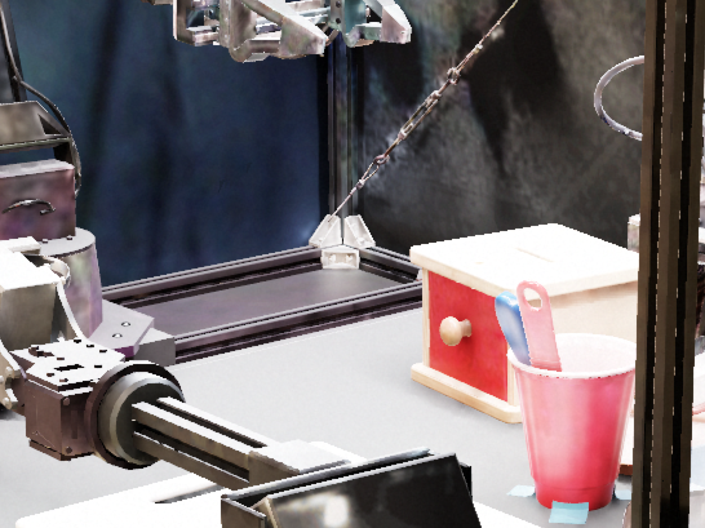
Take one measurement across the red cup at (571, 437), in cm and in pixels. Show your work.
Physical span ≈ 14.5 cm
Endpoints: (571, 333), (571, 524)
Span in the image = 524 − 333 = 191 px
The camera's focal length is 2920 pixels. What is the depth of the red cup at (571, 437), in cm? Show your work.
Depth = focal length × physical span ÷ span in the image = 2920 × 14.5 ÷ 191 = 221.7 cm
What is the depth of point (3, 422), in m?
2.271
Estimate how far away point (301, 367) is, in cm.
242.3
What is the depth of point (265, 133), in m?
2.684
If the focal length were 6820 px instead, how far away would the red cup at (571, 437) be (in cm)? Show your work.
Depth = focal length × physical span ÷ span in the image = 6820 × 14.5 ÷ 191 = 517.7 cm
